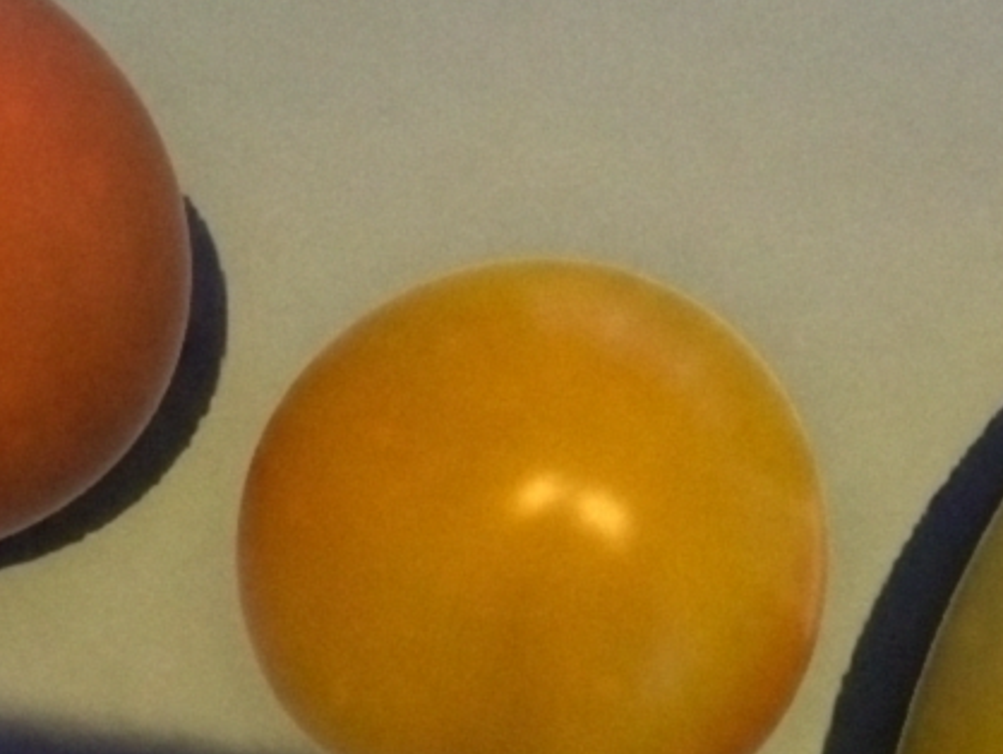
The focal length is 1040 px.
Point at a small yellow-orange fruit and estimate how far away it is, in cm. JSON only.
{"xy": [488, 570], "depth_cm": 8.4}
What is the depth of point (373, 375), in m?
0.09
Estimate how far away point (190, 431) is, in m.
0.15
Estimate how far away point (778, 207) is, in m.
0.16
